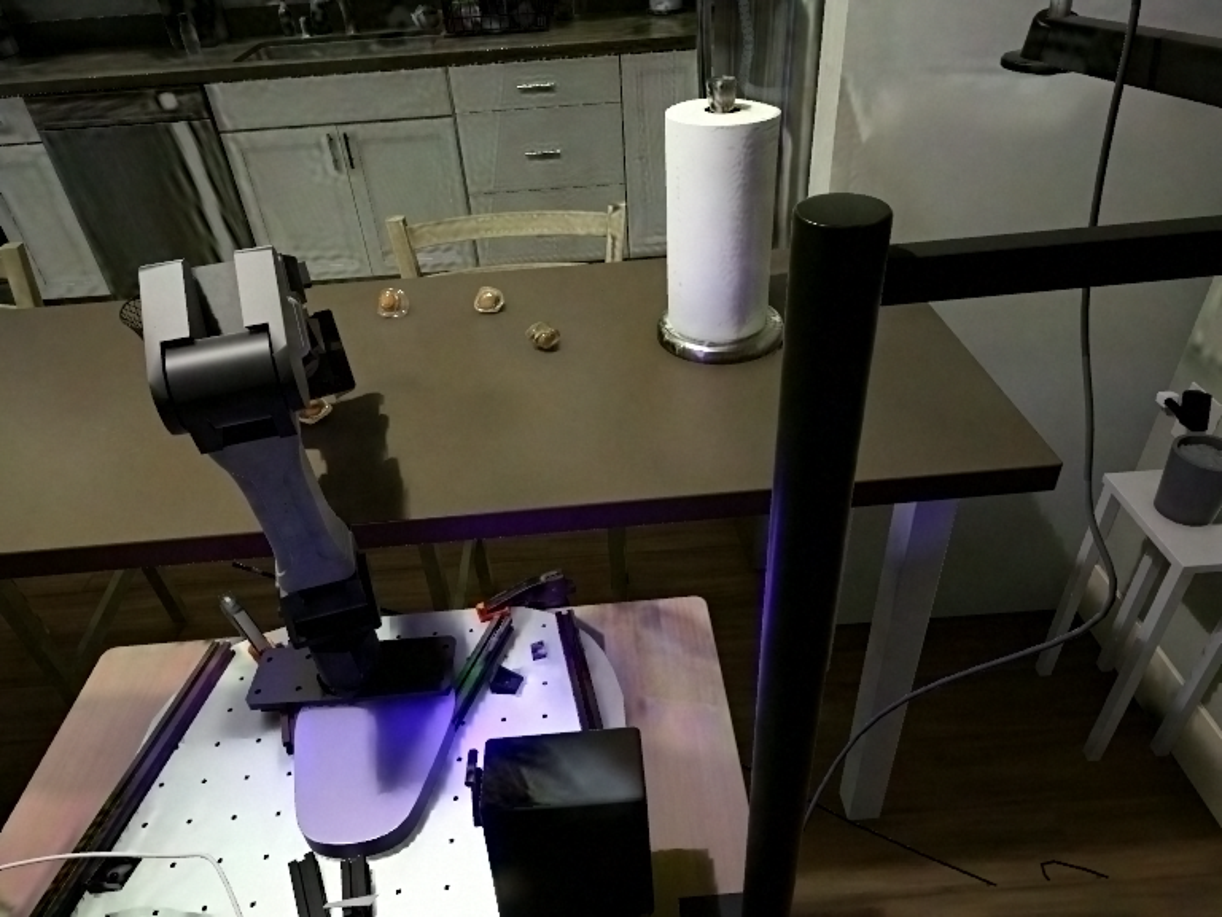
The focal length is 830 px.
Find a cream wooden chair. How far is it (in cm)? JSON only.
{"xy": [576, 218], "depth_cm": 156.0}
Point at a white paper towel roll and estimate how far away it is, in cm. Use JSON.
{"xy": [732, 231], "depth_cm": 103.3}
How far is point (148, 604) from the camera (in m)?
2.113
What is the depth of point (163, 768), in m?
0.789
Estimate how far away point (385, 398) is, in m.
1.102
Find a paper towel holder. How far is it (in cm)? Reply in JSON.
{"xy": [694, 349], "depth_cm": 112.3}
